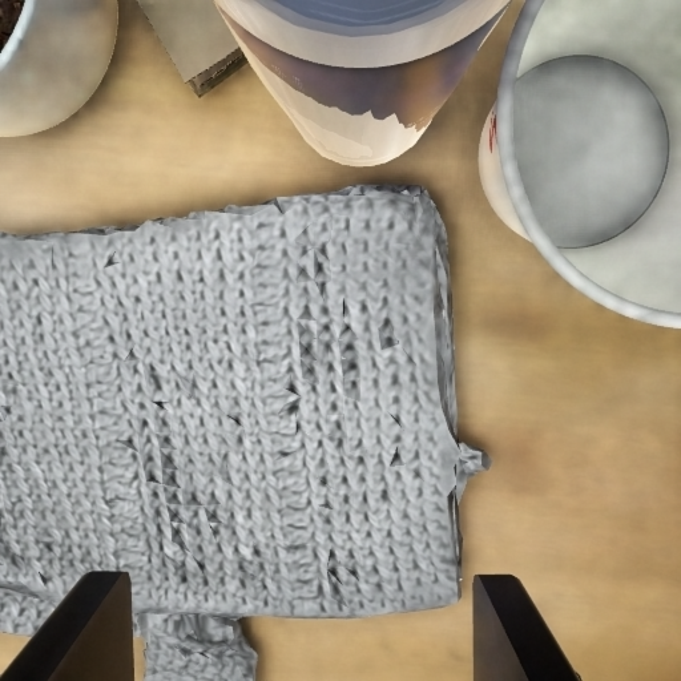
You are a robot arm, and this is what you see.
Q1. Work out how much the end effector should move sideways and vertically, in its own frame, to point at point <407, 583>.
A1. 2.8 centimeters right, 5.2 centimeters down

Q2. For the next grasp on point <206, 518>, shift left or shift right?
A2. left

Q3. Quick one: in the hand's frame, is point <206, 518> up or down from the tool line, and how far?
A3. 2.9 centimeters down

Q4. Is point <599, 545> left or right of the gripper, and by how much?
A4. 9.4 centimeters right

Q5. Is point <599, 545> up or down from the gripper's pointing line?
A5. down

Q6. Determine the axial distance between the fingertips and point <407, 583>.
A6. 11.7 centimeters

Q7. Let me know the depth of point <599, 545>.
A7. 22.6 centimeters

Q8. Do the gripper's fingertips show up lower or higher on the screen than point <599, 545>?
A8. lower

